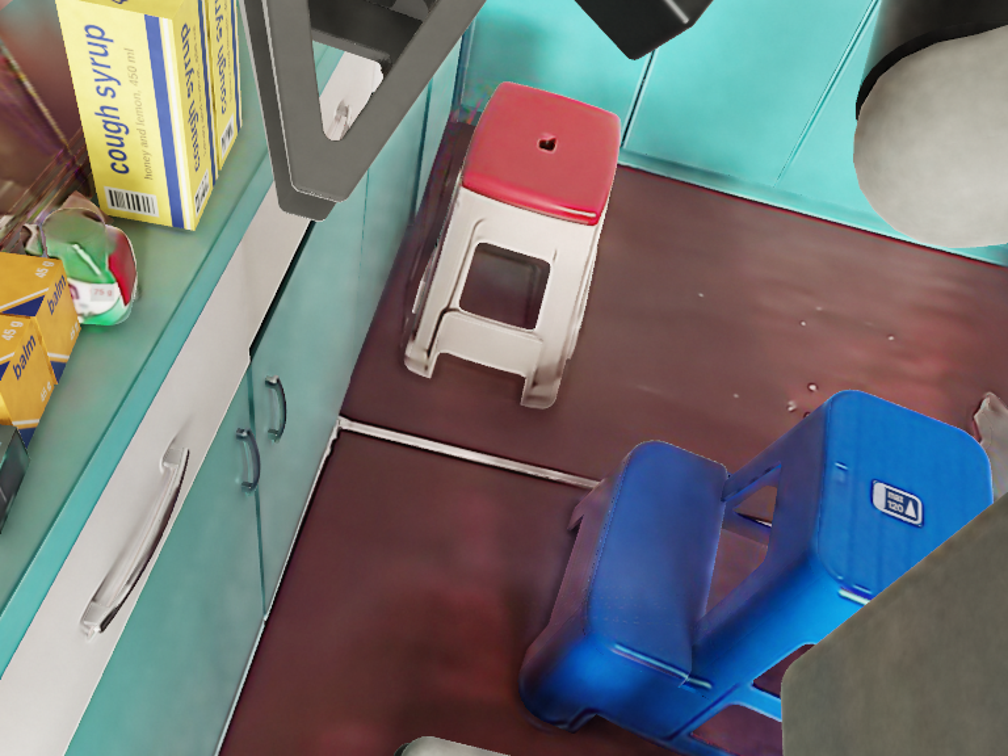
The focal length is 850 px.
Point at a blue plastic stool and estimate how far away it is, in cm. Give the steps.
Location: (614, 647)
Opposite edges: (566, 730), (884, 400)
Apparent size = sqrt((884 - 566)^2 + (730 - 400)^2) = 458 px
Actual size: about 69.6 cm
Distance = focal length * actual size / apparent size = 850 * 69.6 / 458 = 129.2 cm
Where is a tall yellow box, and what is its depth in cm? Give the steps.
Location: (150, 125)
Opposite edges: (81, 118), (212, 108)
Apparent size = sqrt((212 - 81)^2 + (118 - 108)^2) = 131 px
Actual size: about 9.1 cm
Distance = focal length * actual size / apparent size = 850 * 9.1 / 131 = 59.0 cm
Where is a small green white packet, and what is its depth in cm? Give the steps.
Location: (84, 236)
Opposite edges: (51, 213), (129, 313)
Apparent size = sqrt((129 - 51)^2 + (313 - 213)^2) = 127 px
Actual size: about 7.9 cm
Distance = focal length * actual size / apparent size = 850 * 7.9 / 127 = 52.9 cm
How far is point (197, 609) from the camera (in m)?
0.891
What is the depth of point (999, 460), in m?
1.822
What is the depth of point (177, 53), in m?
0.537
